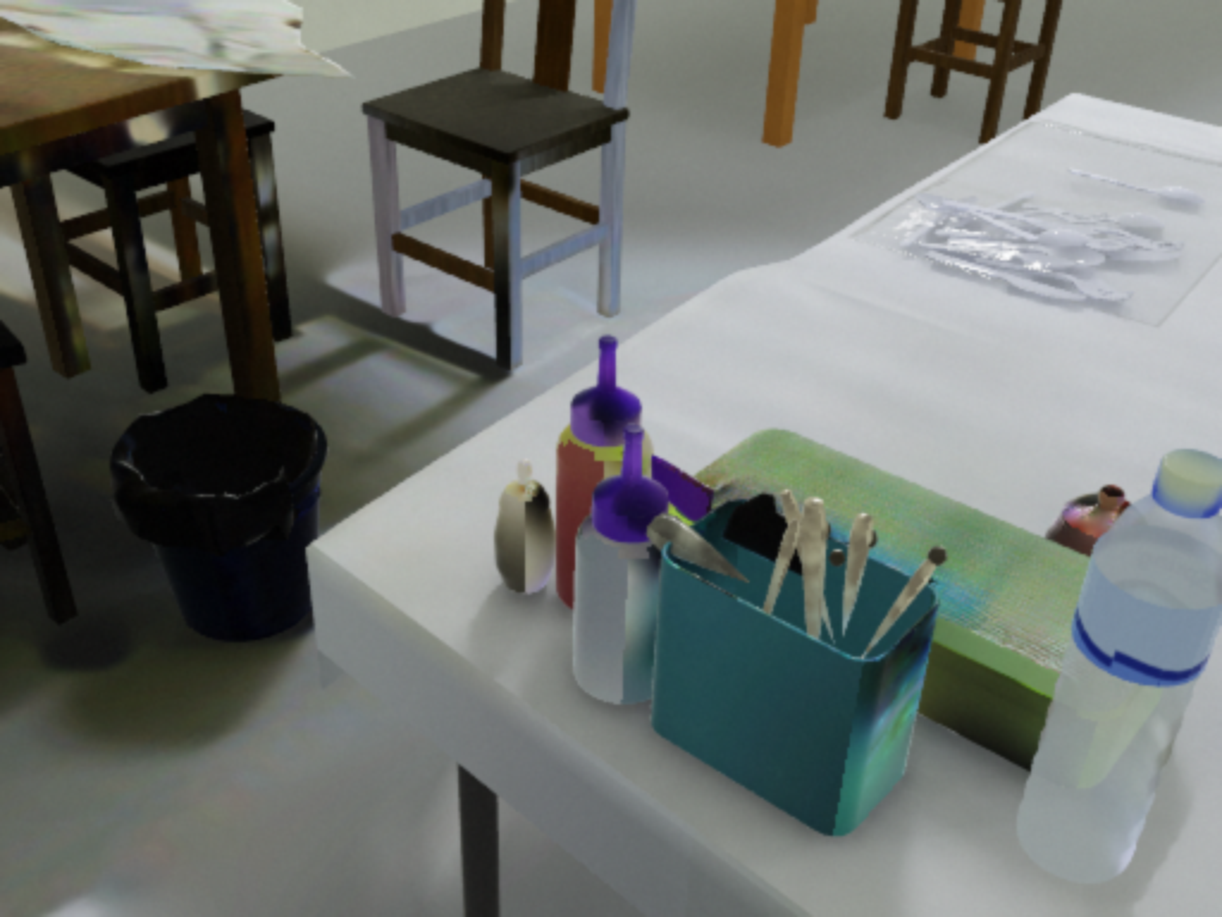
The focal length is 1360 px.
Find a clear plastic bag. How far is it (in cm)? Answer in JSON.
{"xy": [984, 177], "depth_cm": 150.7}
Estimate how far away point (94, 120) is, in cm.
164.0
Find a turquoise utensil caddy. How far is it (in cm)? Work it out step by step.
Pixel: (803, 691)
Edge pixels: (656, 623), (921, 691)
Size in the image = √((921 − 656)² + (691 − 623)²) = 274 px
Real size ≈ 14.5 cm
Depth = focal length × real size ÷ size in the image = 1360 × 14.5 ÷ 274 = 72.0 cm
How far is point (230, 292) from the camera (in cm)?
201.7
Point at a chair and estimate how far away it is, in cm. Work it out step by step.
Pixel: (437, 118)
Edge pixels: (372, 174), (622, 187)
Size in the image = √((622 − 372)² + (187 − 174)²) = 250 px
Real size ≈ 48.0 cm
Depth = focal length × real size ÷ size in the image = 1360 × 48.0 ÷ 250 = 261.1 cm
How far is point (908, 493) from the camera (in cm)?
86.7
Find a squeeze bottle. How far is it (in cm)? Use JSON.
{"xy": [616, 614], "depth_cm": 76.6}
